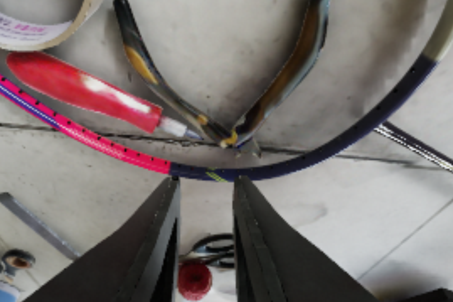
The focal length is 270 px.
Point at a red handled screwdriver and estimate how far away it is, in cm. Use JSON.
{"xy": [29, 64], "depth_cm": 13.1}
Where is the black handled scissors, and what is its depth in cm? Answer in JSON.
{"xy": [213, 258], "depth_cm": 28.8}
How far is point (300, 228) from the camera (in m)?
0.250
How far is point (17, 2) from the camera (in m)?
0.127
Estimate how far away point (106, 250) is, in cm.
5.7
